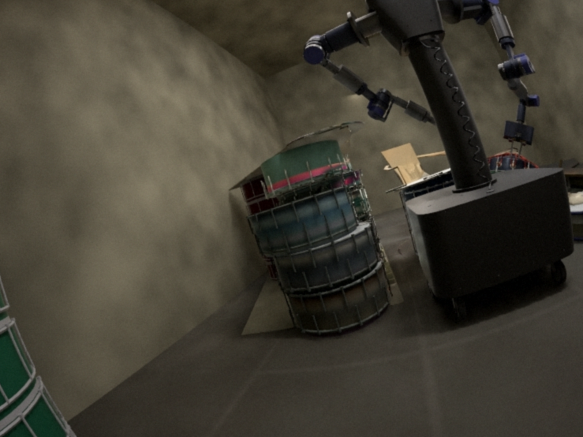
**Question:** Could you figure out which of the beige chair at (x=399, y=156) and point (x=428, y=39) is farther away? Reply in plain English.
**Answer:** The beige chair at (x=399, y=156), it's more distant.

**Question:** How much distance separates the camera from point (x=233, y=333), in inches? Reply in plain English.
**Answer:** Maybe 54.8 in.

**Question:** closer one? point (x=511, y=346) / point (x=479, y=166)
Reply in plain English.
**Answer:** Point (x=511, y=346) is nearer.

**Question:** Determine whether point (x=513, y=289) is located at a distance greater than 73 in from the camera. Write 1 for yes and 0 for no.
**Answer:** 0

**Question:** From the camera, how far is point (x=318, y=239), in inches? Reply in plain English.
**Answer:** Around 41.3 in.

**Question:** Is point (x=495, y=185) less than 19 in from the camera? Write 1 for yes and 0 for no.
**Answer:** 0

